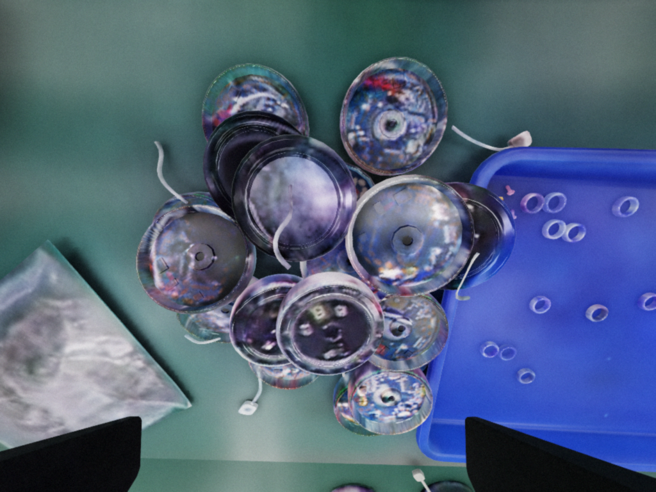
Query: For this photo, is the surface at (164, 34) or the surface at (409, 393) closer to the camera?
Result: The surface at (164, 34).
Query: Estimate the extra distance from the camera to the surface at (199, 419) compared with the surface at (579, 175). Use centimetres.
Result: 7.9 centimeters.
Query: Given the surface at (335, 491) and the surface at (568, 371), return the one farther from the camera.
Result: The surface at (335, 491).
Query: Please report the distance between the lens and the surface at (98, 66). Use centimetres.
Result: 14.8 centimeters.
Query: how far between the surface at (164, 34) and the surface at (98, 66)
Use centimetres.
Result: 4.8 centimeters.
